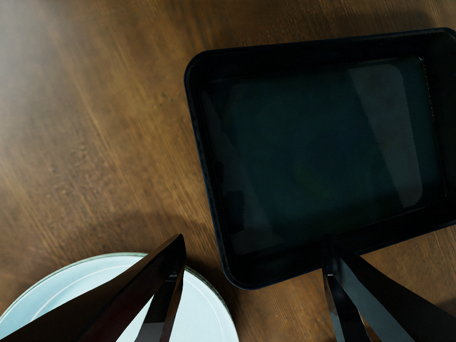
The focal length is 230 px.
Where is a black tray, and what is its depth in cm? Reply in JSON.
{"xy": [294, 135], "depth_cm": 22.6}
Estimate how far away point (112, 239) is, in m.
0.200
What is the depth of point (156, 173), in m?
0.208
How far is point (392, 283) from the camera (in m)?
0.062
